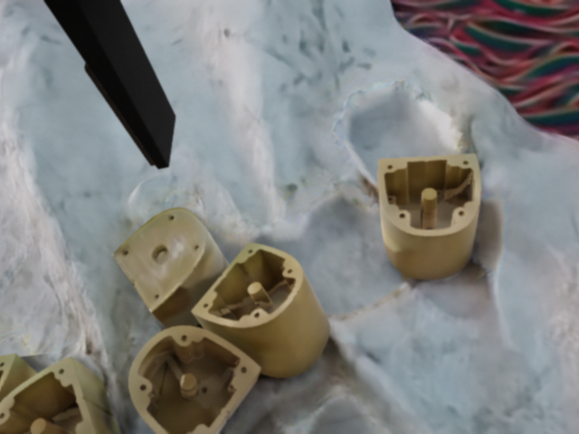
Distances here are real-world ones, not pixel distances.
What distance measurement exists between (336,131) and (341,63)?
0.077 m

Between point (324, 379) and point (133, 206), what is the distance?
0.535ft

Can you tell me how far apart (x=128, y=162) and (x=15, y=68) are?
115 mm

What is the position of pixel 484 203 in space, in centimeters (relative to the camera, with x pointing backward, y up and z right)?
(-27.5, 0.7, 9.9)

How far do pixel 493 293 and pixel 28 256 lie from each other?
267 mm

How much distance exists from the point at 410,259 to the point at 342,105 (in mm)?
113

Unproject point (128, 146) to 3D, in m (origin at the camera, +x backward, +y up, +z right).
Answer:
(-0.383, 0.050, -0.113)

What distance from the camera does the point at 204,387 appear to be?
0.259 metres

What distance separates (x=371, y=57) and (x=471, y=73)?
0.072m

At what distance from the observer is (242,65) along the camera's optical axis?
0.364 meters

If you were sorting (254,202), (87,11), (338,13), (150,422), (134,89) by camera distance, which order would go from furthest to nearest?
(338,13), (254,202), (150,422), (134,89), (87,11)

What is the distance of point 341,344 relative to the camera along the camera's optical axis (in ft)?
0.843

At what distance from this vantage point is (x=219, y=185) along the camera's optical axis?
0.329 meters

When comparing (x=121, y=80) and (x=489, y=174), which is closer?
(x=121, y=80)

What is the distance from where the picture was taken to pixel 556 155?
27.2 centimetres

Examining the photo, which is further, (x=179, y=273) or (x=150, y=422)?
(x=179, y=273)

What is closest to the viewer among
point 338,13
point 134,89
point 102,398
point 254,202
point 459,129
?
point 134,89

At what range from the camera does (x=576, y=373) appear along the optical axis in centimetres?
22.0

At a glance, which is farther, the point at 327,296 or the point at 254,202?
the point at 254,202

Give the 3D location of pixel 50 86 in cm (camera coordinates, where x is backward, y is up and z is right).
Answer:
(-37.9, 9.1, -16.6)

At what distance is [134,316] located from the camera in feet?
0.942

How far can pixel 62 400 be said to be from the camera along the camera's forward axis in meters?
0.266

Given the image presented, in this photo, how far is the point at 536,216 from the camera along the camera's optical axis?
0.245m
